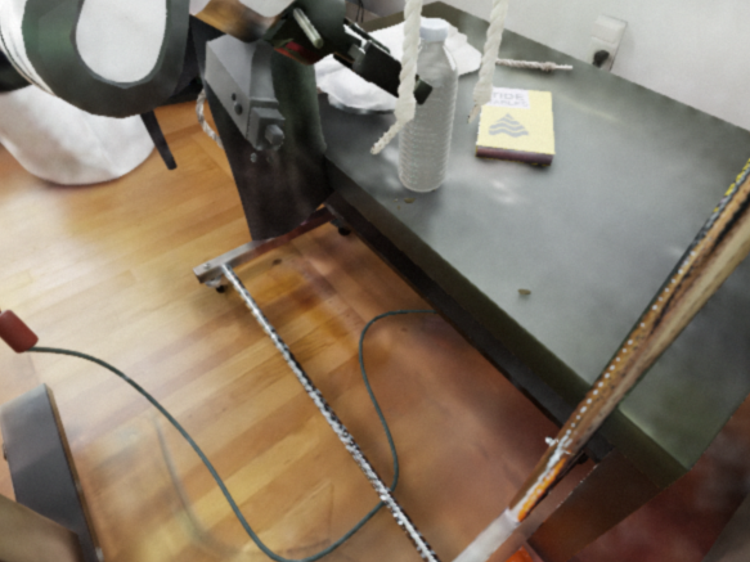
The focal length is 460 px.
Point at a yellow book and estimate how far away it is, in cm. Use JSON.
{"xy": [524, 140], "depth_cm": 64.6}
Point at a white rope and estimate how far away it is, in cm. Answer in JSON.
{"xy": [405, 108], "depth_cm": 35.5}
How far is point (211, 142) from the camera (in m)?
1.48
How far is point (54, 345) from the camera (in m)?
0.96
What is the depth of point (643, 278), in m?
0.50
